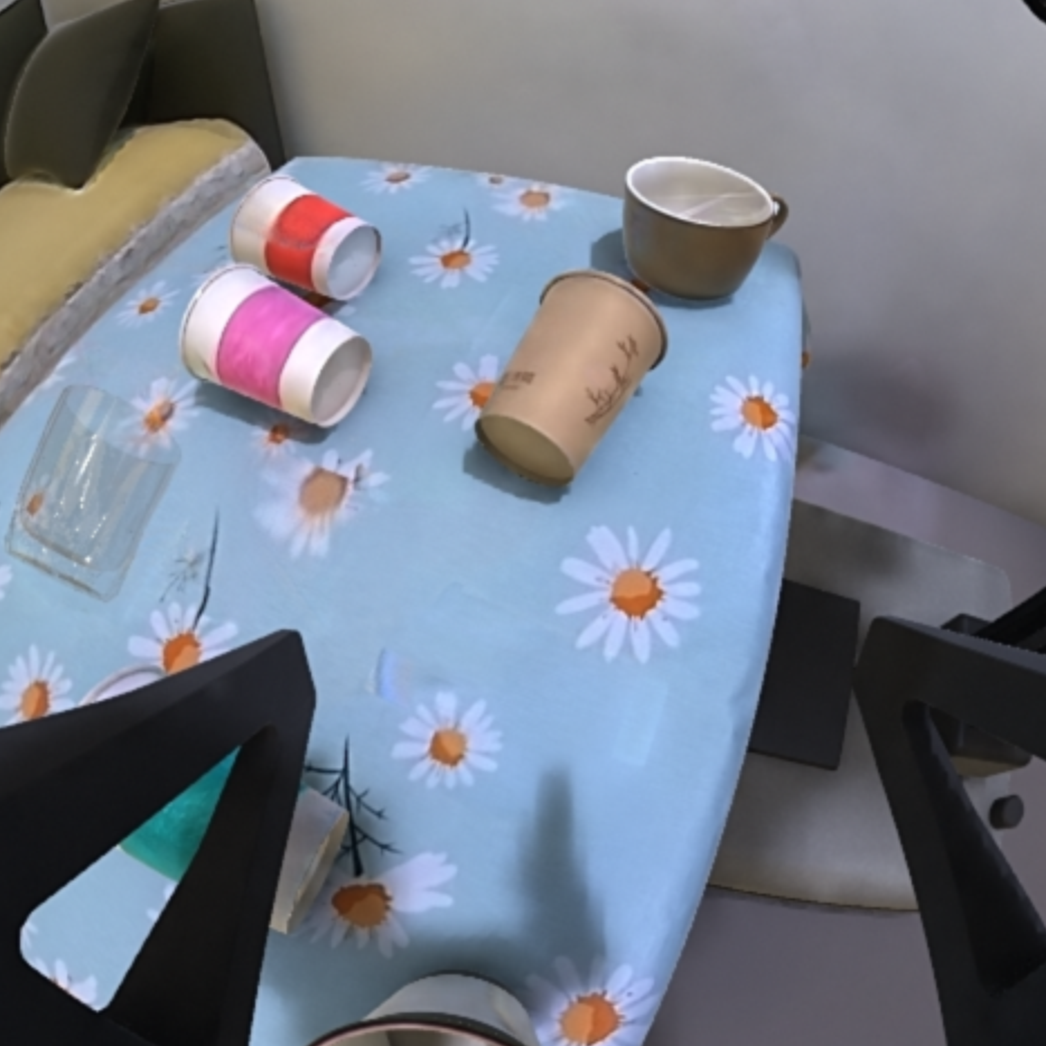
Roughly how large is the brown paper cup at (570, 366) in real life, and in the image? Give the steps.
True span ≈ 10.9 cm
Endpoints: (499, 462), (631, 285)
Span in pixels = sqrt((631 - 499)^2 + (462 - 285)^2) = 221 px
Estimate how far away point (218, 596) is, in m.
0.239
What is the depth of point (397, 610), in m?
0.239
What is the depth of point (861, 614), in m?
0.549
